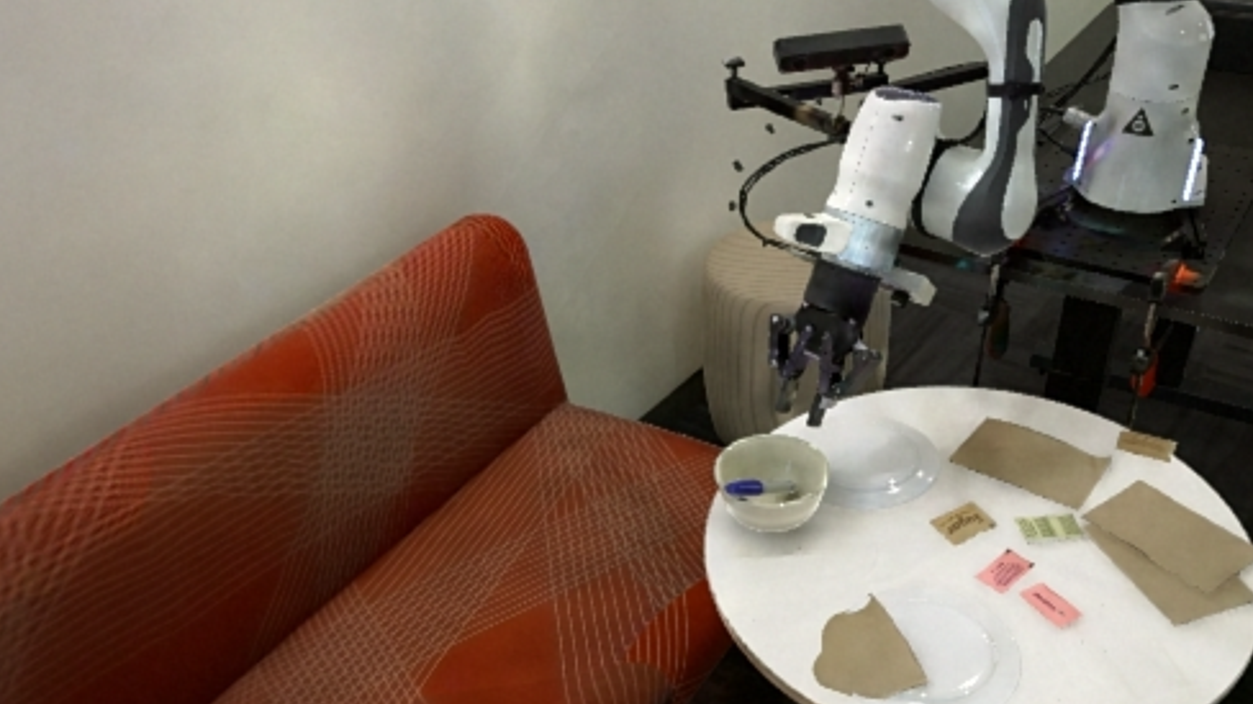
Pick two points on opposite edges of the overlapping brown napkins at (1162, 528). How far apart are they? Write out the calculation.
Actual span ≈ 15.8 cm
Endpoints: (1112, 498), (1235, 572)
Span in pixels = √((1235 - 1112)² + (572 - 498)²) = 144 px
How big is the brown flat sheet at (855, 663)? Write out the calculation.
Actual span ≈ 9.9 cm
Endpoints: (819, 685), (903, 635)
Span in pixels = √((903 - 819)² + (685 - 635)²) = 98 px
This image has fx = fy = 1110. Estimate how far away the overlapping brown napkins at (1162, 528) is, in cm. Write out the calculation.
Distance from the camera = focal length · actual span / span in pixels = 1110 · 15.8 / 144 = 121.8 cm
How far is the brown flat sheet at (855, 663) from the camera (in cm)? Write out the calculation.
Distance from the camera = focal length · actual span / span in pixels = 1110 · 9.9 / 98 = 112.1 cm
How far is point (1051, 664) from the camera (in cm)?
111.4
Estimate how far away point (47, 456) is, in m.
1.408
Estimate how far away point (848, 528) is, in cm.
127.8
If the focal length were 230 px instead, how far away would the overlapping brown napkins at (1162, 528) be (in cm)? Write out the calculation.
Distance from the camera = focal length · actual span / span in pixels = 230 · 15.8 / 144 = 25.2 cm
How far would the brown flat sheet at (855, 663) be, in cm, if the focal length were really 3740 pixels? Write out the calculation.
Distance from the camera = focal length · actual span / span in pixels = 3740 · 9.9 / 98 = 377.8 cm
